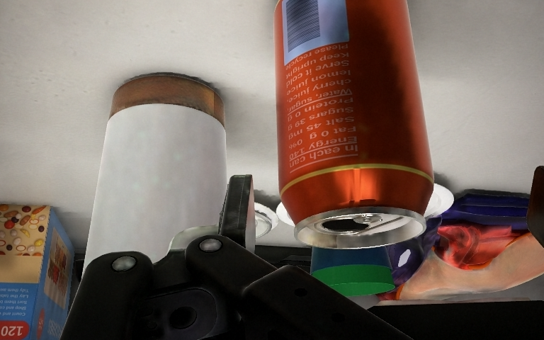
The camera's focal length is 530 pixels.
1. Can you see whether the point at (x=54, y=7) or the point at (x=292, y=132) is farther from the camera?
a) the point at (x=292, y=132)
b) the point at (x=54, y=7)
b
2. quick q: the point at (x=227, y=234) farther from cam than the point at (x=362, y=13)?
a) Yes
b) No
b
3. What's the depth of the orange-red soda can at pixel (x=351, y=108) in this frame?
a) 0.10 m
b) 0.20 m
b
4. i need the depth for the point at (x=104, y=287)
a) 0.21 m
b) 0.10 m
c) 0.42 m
b
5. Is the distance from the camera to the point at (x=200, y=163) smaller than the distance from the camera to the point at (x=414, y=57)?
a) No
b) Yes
a
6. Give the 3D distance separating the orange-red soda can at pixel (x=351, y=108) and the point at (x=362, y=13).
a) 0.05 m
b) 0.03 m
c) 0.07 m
a
